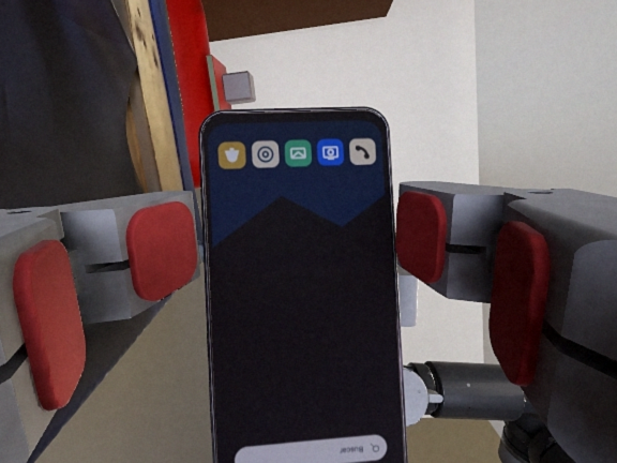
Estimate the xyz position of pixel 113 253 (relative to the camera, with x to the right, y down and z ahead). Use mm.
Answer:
(-57, 6, 96)

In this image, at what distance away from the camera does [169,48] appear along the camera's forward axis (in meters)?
0.480

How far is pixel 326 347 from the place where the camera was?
14.1cm

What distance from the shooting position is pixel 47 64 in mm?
268

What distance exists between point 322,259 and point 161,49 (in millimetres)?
453

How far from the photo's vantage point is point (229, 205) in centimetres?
13.8

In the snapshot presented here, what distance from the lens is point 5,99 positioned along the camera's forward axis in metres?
0.228

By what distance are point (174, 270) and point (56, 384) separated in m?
0.058

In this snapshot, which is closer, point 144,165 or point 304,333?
point 304,333

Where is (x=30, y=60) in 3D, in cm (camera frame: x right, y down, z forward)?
(-21.4, -13.1, 25.1)

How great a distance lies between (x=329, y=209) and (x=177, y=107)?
0.436 m

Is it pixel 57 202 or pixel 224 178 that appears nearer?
pixel 224 178

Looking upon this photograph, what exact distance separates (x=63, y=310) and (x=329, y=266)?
95 mm

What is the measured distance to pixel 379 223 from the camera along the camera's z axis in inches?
5.68

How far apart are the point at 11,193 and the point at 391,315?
26.2 cm

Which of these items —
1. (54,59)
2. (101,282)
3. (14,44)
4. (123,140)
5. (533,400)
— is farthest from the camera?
(123,140)

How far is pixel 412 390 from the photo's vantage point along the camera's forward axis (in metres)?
0.468

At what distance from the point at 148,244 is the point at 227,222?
3.9 cm

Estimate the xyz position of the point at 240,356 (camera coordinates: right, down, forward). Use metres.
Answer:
(-0.028, 0.051, 0.137)

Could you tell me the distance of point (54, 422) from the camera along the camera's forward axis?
0.775ft

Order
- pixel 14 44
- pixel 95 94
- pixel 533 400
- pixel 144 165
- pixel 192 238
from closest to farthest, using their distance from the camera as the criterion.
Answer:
pixel 533 400 < pixel 192 238 < pixel 14 44 < pixel 95 94 < pixel 144 165

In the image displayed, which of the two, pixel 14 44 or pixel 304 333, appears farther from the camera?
pixel 14 44

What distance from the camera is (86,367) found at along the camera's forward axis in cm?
27.1
